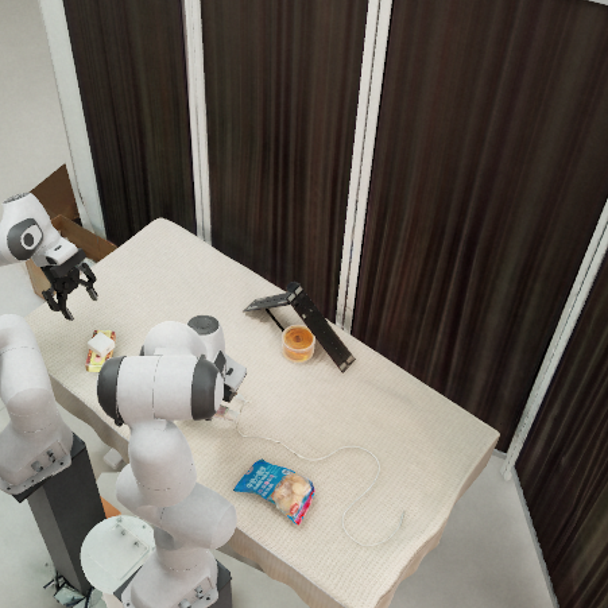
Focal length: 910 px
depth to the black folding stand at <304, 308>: 7.8ft
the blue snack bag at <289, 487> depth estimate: 7.0ft
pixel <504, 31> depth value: 6.4ft
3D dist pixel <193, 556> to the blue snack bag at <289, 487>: 1.2ft
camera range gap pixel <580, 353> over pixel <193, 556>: 1.8ft
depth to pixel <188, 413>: 5.0ft
